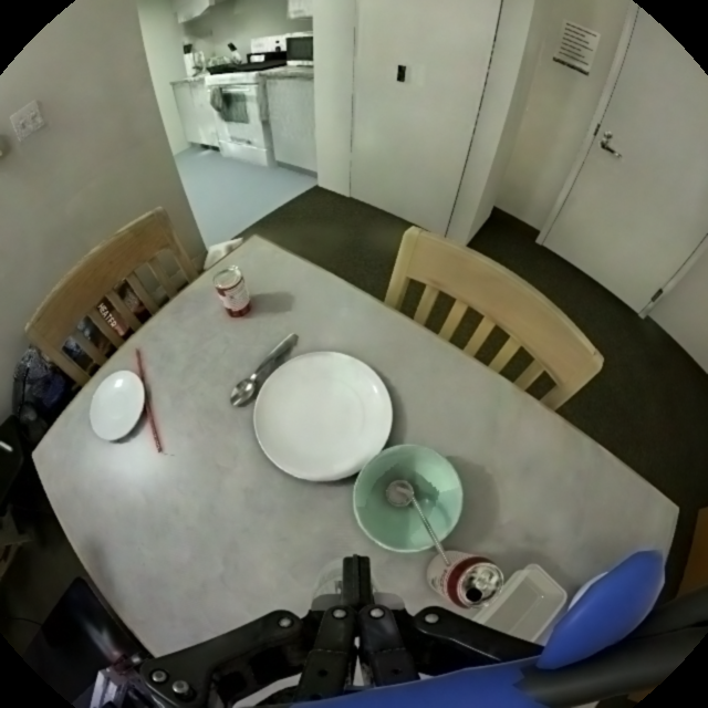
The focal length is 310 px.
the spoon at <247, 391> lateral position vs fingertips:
left 17.4 cm
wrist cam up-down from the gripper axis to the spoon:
up 6.1 cm
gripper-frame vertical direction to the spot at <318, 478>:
down
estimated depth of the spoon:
48.0 cm
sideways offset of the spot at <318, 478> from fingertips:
left 5.1 cm
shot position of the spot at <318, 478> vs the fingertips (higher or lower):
higher
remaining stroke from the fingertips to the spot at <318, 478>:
27.7 cm
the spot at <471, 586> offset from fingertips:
right 12.3 cm, down 13.6 cm, forward 12.8 cm
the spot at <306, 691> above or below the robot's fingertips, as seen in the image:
below
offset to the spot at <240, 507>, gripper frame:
left 16.5 cm, down 10.4 cm, forward 26.9 cm
